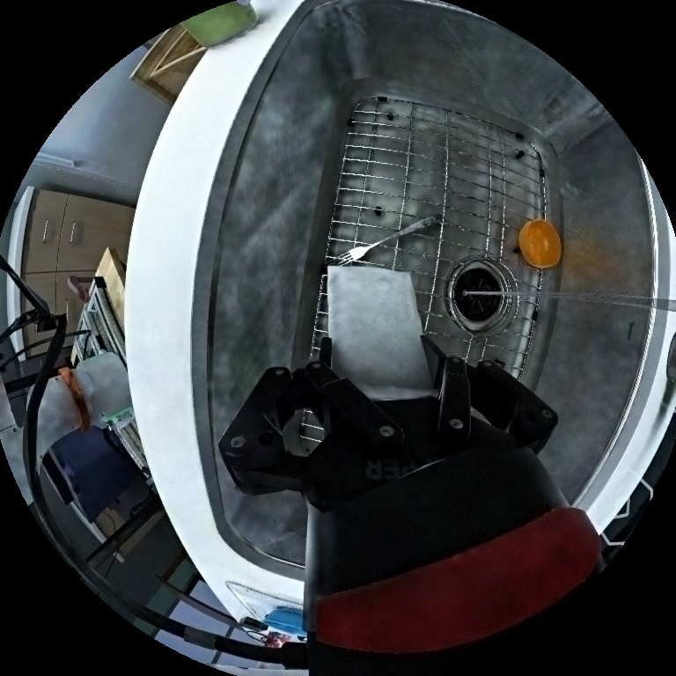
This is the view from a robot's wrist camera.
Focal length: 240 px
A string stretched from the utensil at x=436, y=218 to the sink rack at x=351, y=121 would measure 21.6 cm.
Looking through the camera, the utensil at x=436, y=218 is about 29.6 cm away.
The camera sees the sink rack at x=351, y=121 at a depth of 28.4 cm.
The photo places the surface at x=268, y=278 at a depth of 23.2 cm.
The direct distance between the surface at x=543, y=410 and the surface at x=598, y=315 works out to 26.7 cm.
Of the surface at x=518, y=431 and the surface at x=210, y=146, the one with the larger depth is the surface at x=210, y=146.
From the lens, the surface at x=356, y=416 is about 8.1 cm away.
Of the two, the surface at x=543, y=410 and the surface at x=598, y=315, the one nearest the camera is the surface at x=543, y=410.
